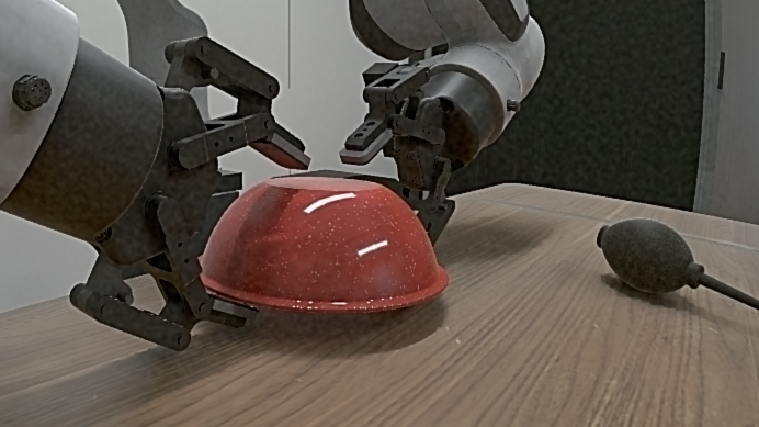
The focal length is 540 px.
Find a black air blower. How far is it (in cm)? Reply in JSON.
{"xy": [650, 265], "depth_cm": 33.1}
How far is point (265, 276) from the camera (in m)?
0.279
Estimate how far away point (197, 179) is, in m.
0.247
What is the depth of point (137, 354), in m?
0.263
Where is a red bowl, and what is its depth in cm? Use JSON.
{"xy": [319, 262], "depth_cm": 27.4}
